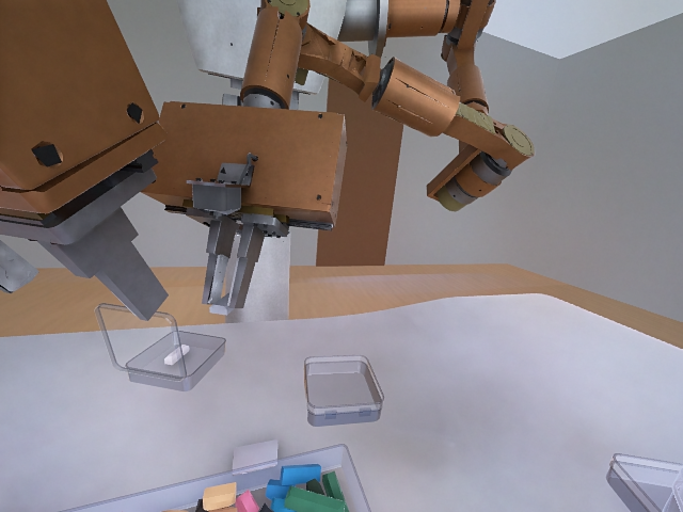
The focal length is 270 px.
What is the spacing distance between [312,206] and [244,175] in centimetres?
5.6

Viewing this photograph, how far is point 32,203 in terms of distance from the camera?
59 mm

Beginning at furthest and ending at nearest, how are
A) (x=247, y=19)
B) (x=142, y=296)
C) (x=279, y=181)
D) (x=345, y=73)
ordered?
(x=247, y=19) > (x=345, y=73) > (x=279, y=181) > (x=142, y=296)

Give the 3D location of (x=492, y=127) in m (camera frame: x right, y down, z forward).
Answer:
(0.201, -0.171, 0.358)

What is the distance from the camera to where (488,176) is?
40.0 centimetres

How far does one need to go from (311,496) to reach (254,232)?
16.9 centimetres

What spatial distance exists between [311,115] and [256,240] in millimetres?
110

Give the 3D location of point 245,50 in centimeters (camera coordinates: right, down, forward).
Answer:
(-17.2, -36.9, 48.3)

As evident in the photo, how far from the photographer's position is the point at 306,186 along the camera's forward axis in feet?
0.673

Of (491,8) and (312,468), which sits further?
(491,8)

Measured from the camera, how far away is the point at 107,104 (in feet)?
0.228

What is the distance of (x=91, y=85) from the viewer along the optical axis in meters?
0.065

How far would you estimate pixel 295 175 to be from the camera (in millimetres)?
207

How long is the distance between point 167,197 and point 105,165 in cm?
17.2

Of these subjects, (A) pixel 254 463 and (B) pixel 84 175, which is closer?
(B) pixel 84 175

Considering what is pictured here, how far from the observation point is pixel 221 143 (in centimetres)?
21.7

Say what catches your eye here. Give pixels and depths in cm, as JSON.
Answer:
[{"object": "empty clear small box", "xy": [359, 399], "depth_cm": 18.8}, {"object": "small clear plastic box", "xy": [160, 336], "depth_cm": 17.7}]

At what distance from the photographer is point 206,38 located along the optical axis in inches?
18.26
